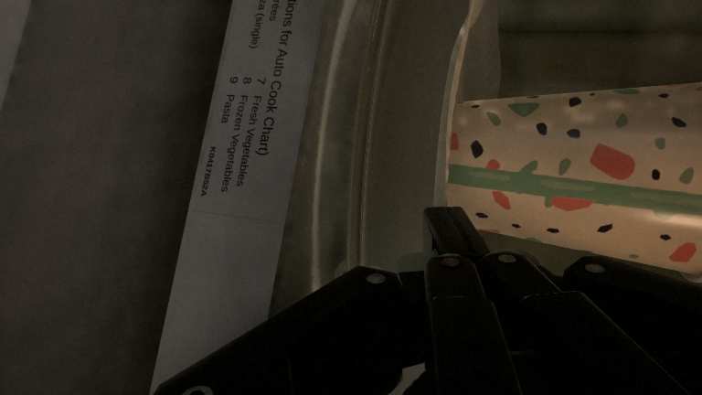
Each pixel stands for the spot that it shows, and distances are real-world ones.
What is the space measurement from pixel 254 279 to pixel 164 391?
0.164ft

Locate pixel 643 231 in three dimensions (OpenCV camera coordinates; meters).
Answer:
(0.119, 0.014, 0.219)

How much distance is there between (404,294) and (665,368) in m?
0.06

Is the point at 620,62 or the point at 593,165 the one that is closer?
the point at 593,165

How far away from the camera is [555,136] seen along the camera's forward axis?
8.88 inches

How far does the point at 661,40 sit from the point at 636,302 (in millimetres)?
344

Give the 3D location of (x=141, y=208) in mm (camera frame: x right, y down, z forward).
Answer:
(-59, 3, 152)

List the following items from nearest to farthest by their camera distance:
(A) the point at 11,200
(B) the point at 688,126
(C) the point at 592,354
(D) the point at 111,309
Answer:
(C) the point at 592,354 → (A) the point at 11,200 → (D) the point at 111,309 → (B) the point at 688,126

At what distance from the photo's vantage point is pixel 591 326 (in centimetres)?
9.1

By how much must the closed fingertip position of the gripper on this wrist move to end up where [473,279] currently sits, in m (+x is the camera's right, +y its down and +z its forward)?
(-0.003, 0.005, -0.055)

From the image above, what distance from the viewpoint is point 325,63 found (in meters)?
0.15

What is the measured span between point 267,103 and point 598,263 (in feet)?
0.29

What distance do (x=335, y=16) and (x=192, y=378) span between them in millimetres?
102

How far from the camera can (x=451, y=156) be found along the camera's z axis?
23.9 cm

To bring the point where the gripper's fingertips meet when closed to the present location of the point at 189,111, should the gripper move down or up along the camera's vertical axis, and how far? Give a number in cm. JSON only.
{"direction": "up", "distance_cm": 3.9}

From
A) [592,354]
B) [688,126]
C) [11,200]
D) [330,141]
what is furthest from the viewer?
[688,126]

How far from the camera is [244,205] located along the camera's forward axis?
13.9cm

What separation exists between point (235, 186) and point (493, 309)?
0.243ft

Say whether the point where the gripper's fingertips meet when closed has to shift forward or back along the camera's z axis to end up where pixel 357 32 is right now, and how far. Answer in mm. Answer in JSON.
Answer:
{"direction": "forward", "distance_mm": 29}

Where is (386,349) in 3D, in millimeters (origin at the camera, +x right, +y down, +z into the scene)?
(8, 33, 117)

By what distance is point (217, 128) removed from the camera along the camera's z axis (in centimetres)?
14.6

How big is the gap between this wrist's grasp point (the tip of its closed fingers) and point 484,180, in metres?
0.07

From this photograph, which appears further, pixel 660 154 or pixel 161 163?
pixel 660 154

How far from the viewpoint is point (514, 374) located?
0.264ft

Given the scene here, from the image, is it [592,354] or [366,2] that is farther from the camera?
[366,2]

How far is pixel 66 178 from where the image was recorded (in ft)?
0.42

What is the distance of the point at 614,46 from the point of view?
395 mm
